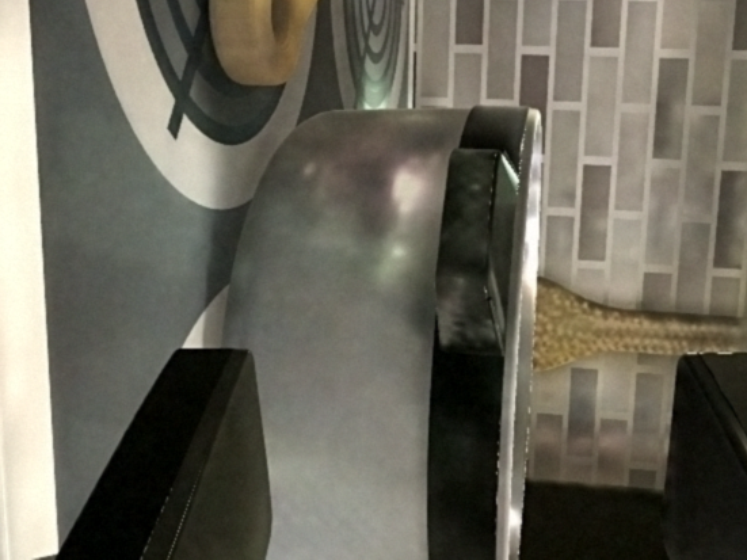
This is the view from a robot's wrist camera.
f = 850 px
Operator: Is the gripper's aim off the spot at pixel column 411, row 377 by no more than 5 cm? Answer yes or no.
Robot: Yes
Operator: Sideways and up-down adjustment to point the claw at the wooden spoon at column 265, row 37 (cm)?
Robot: Jog 3.4 cm left and 2.7 cm up.
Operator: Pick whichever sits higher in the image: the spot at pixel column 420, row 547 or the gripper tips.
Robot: In the image, the gripper tips appear higher than the spot at pixel column 420, row 547.
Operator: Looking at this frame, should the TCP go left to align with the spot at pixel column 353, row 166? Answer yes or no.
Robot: Yes
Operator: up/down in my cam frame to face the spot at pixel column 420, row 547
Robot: Move the hand down.
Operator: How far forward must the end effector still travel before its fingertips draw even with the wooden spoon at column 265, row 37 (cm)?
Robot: 8.8 cm forward.
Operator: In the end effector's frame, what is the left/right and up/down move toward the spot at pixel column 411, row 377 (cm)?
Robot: Shift 0.7 cm left and 3.0 cm down.
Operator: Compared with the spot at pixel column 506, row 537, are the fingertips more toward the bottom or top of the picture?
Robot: The fingertips are nearer the top of the picture than the spot at pixel column 506, row 537.
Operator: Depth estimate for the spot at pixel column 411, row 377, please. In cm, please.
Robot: The spot at pixel column 411, row 377 sits about 15.5 cm away.
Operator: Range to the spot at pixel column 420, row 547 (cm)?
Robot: I'd estimate 16.3 cm.
